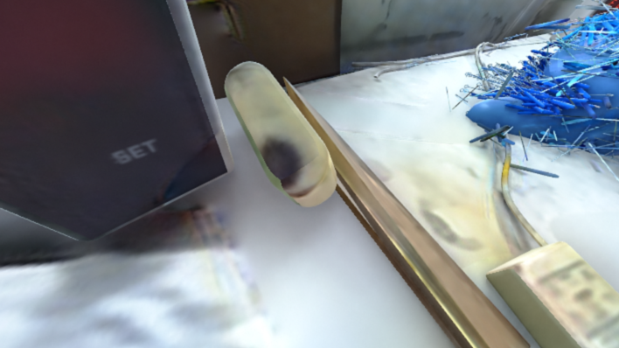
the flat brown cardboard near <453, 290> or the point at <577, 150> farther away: the point at <577, 150>
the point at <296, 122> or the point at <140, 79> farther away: the point at <296, 122>
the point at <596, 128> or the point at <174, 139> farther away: the point at <596, 128>
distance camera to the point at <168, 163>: 12.8 centimetres
